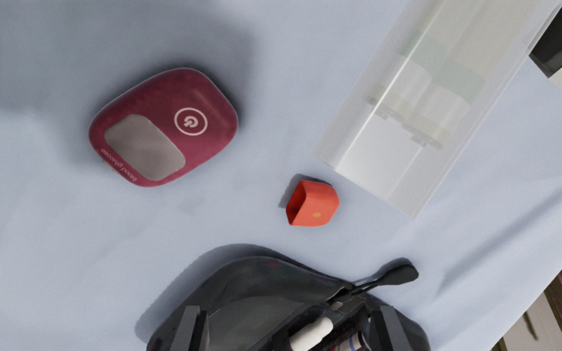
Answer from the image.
left or right from the jaws to the red cap at (319, 207) ... right
alignment offset from the gripper axis to the dark red glucose meter ... 2.3 in to the left; 1.0 in up
claw tip to pixel (199, 292) distance ... 7.2 in
lateral and vertical fingertip move to pixel (141, 126) ... 2.9 in to the left; 1.3 in up
side shift to align with pixel (174, 155) ... 2.3 in to the left
fingertips to the red cap at (319, 207) along approach axis ... 5.0 in
the dark red glucose meter forward separation from the jaw tips along the tool axis ... 4.5 in
